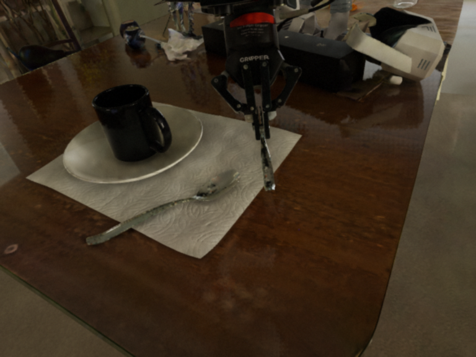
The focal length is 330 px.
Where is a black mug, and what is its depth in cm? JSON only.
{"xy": [123, 135], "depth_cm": 47.7}
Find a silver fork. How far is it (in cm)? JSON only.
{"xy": [267, 182], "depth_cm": 41.7}
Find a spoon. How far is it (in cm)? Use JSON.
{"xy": [208, 190], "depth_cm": 44.8}
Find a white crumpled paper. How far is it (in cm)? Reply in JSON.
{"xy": [172, 50], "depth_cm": 88.7}
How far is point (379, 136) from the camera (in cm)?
51.8
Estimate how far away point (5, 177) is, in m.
0.530
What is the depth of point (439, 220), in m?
1.371
